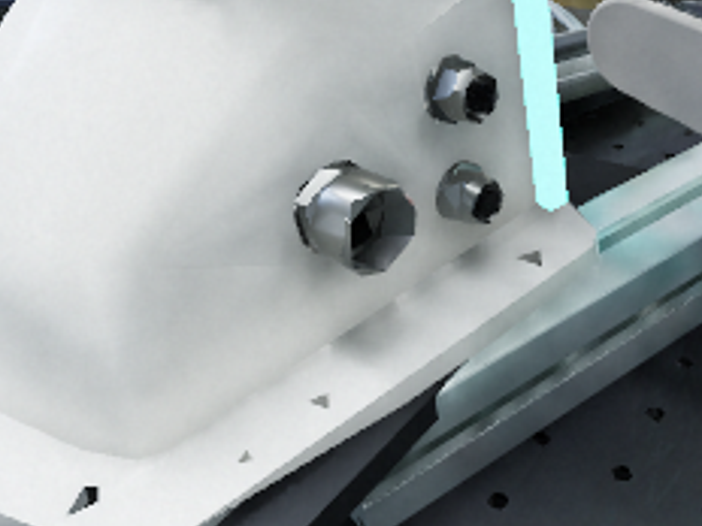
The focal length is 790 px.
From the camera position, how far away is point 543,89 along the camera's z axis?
215 millimetres

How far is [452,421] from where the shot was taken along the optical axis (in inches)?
8.05

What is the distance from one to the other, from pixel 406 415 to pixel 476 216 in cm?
5.8

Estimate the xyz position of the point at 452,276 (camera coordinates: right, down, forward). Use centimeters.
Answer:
(2.9, 0.4, 22.2)

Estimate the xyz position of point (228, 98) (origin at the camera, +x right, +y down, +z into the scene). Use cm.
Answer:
(-2.5, -3.5, 16.9)

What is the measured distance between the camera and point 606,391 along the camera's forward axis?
0.241 meters

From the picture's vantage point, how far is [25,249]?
0.169 metres

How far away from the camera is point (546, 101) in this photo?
218mm

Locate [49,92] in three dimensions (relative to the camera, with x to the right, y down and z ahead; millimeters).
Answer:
(-66, -38, 178)

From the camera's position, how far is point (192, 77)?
16.8 cm

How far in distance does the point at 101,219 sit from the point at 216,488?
0.063 metres

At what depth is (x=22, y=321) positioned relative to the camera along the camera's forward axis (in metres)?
0.174

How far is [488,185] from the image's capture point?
0.212 m

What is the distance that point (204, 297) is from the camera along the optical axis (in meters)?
0.173
